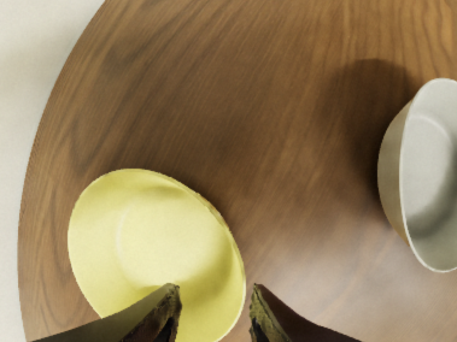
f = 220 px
approach-axis distance from the fingertips to the light gray bowl located at 443,193 (cm) = 3.2
the spot at 60,146 depth (cm) = 17.1
the spot at 60,146 left/right of gripper = left
the spot at 27,172 along-axis offset from fingertips (cm) = 11.7
wrist cam up-down from the gripper axis to the light gray bowl located at 443,193 (cm; use signs: + is up) = 3.5
